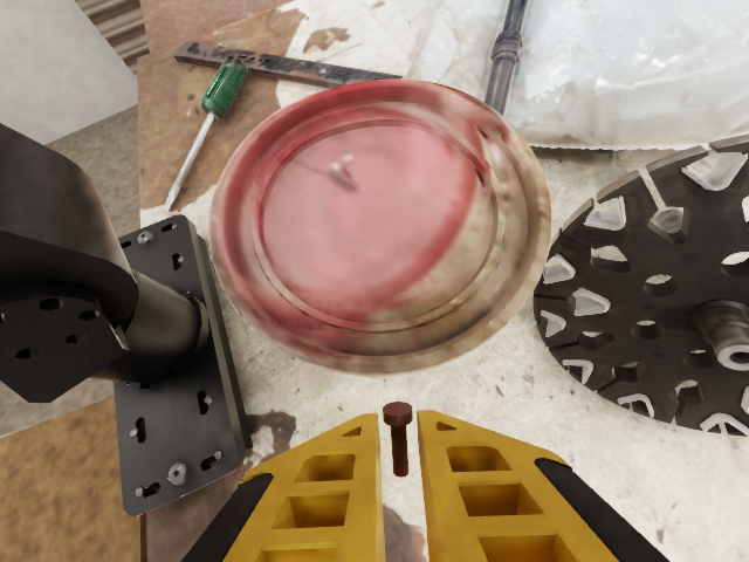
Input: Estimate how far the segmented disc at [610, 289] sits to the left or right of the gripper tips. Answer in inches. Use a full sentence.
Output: To line the gripper up with the segmented disc at [610, 289], it needs to move 4.6 inches right.
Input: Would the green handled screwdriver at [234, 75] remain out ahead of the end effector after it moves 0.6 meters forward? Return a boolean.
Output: False
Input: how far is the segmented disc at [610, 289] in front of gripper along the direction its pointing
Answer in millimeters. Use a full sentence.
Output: Along the gripper's pointing direction, the segmented disc at [610, 289] lies ahead of the fingertips by 83 millimeters.
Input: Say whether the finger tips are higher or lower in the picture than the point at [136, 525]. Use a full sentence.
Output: The finger tips are higher in the picture.
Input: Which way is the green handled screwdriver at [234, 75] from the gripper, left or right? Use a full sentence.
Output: Aligning the TCP with the green handled screwdriver at [234, 75] requires a shift to the left.
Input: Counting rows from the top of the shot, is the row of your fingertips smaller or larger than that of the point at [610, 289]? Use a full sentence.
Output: The row number is larger for the fingertips.
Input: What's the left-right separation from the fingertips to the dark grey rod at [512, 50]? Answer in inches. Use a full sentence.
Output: The left/right displacement of the dark grey rod at [512, 50] relative to the tool tip is 3.7 inches right.
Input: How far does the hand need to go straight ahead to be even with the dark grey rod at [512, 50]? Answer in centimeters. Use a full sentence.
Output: The gripper's remaining advance to be level with the dark grey rod at [512, 50] is 21.6 centimeters.
